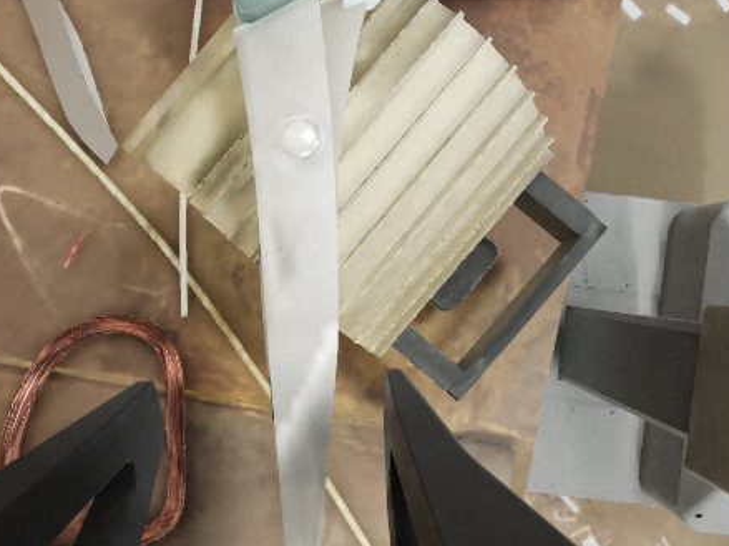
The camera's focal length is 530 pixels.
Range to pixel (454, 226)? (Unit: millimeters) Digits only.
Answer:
205
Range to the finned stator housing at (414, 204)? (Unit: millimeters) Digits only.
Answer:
196
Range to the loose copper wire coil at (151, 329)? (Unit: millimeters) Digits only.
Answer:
289
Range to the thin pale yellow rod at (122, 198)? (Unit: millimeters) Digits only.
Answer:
293
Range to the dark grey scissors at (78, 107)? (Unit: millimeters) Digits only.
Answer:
291
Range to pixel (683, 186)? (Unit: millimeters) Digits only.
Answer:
1131
